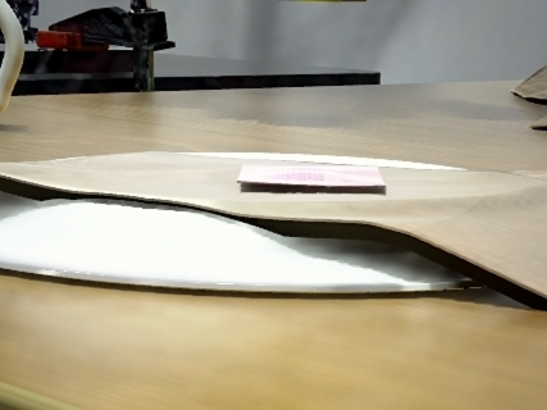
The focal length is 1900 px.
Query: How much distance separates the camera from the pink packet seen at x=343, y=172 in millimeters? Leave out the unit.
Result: 481
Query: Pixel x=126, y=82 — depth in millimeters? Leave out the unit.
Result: 1014
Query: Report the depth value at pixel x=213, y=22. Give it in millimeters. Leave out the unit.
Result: 1580
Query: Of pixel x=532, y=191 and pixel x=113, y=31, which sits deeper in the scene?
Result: pixel x=113, y=31
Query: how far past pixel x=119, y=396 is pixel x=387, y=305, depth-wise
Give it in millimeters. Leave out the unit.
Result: 87
